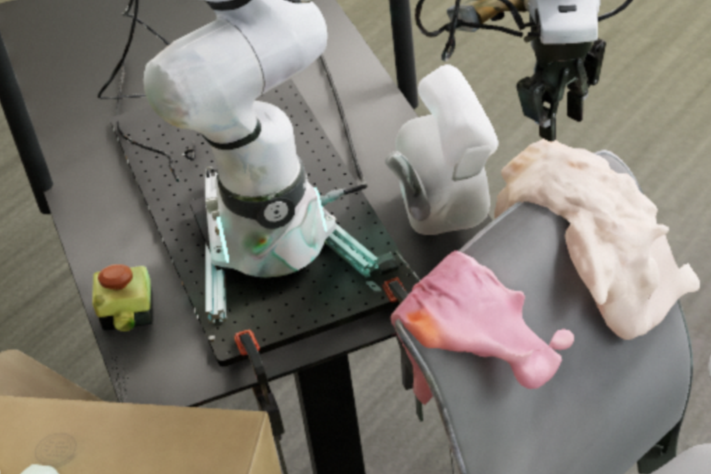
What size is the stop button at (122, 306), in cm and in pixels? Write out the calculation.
True span ≈ 9.3 cm
Opposite edges: (122, 264), (122, 331)
Apparent span = 331 - 264 = 67 px
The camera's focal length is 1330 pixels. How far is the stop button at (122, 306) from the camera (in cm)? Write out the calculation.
Depth = focal length × true span / apparent span = 1330 × 9.3 / 67 = 184.6 cm
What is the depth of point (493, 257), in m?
1.64
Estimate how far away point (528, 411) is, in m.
1.69
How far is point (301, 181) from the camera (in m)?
1.84
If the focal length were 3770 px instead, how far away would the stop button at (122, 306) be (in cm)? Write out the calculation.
Depth = focal length × true span / apparent span = 3770 × 9.3 / 67 = 523.3 cm
